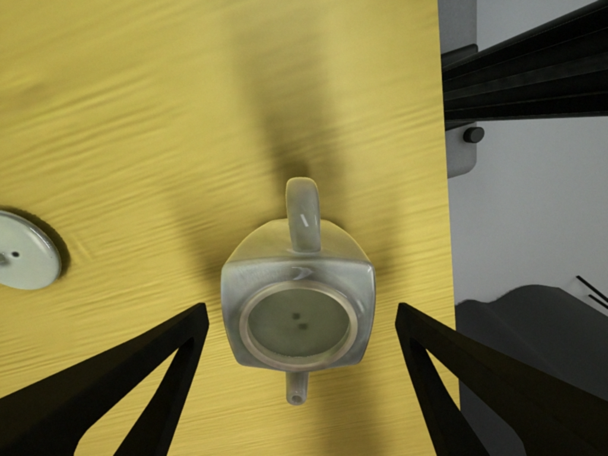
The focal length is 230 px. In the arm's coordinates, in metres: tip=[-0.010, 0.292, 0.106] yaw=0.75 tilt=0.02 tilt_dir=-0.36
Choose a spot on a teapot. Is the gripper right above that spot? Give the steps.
Teapot: pixel (299, 296)
Where the gripper would land: (301, 258)
Gap right in the picture ≈ -0.002 m
Gap up in the picture ≈ -0.020 m
Picture right, in the arm's axes = (cos(yaw), sin(yaw)) = (cos(0.75), sin(0.75)) = (0.732, 0.682)
Picture up, in the arm's axes = (-sin(yaw), cos(yaw)) = (-0.682, 0.732)
Move = gap right * picture right + gap up * picture up = -0.002 * (0.732, 0.682) + (-0.020) * (-0.682, 0.732) = (0.012, -0.016) m
New position = tip + move = (-0.010, 0.292) + (0.012, -0.016) = (0.002, 0.276) m
Distance to move = sqrt(0.012^2 + (-0.016)^2) = 0.02000 m
Lined up (within 0.02 m)? 0.02000 >= 0.02, so no
